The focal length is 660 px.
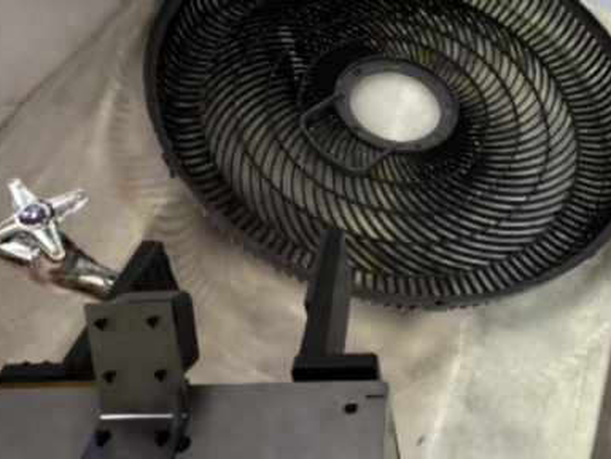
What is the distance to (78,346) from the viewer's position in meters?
0.246

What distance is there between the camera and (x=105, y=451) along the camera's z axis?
0.621 feet

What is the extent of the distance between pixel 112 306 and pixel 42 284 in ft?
0.657

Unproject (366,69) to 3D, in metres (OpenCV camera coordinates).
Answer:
(0.067, -0.174, 0.719)

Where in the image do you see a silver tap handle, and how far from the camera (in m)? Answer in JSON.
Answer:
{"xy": [31, 212], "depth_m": 0.328}

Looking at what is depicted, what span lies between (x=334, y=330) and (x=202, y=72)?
51.2cm

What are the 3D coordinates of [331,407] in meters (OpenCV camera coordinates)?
(0.008, 0.051, 0.189)

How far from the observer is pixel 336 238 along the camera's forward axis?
0.273 meters

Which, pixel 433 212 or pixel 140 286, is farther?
pixel 433 212

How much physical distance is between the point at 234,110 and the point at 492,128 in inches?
10.65

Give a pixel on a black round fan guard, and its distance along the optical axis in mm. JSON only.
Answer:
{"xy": [336, 64], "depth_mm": 721}

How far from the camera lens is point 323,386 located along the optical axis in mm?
196

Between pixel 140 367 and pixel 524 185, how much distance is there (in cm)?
54.0

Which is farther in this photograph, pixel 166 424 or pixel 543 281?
pixel 543 281

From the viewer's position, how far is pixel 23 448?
19.9 centimetres

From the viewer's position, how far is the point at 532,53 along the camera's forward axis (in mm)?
761

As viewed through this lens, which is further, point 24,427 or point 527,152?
point 527,152

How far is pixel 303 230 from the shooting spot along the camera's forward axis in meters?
0.610

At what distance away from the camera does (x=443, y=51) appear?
747 millimetres
